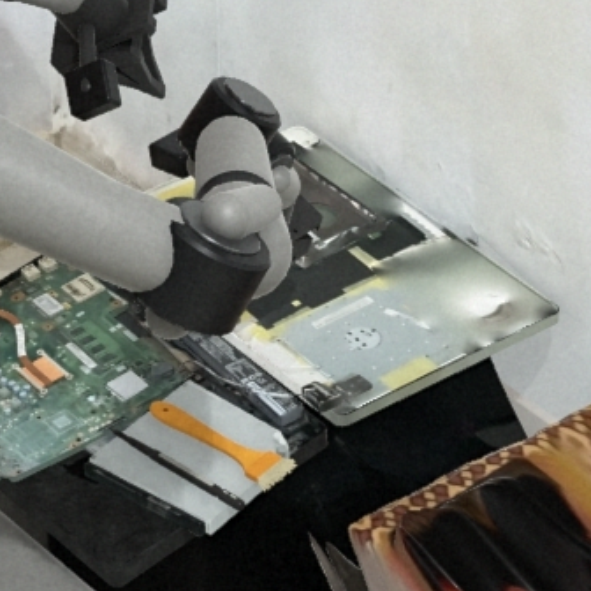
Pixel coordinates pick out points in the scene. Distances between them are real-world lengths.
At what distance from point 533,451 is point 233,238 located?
35.5cm

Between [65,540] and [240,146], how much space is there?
14.79 inches

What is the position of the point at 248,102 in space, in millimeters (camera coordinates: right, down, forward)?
(-36, -147, 2825)

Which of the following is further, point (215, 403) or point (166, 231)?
point (215, 403)

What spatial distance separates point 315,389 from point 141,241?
50.0 cm

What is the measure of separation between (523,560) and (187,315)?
35.4cm

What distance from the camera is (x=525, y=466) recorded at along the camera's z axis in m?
2.78

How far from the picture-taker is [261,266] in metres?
2.57

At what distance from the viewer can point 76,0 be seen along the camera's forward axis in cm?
316.4

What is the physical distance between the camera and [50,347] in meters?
3.08

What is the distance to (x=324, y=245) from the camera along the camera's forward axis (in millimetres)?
3174

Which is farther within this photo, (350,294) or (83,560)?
(350,294)

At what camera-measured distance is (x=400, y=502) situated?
275.1 cm

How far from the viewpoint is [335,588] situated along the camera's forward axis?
286.1cm

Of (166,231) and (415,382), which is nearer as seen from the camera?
(166,231)

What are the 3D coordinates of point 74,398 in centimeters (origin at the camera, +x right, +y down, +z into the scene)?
(-18.1, 8.4, 302.9)

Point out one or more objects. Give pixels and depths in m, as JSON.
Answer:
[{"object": "black precision screwdriver", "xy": [180, 470], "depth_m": 2.924}, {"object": "light grey optical drive", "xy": [124, 466], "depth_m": 2.941}, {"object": "copper heat sink", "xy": [41, 370], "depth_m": 3.051}, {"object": "orange brush", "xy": [171, 415], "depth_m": 2.977}]

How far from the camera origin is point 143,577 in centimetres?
299.5
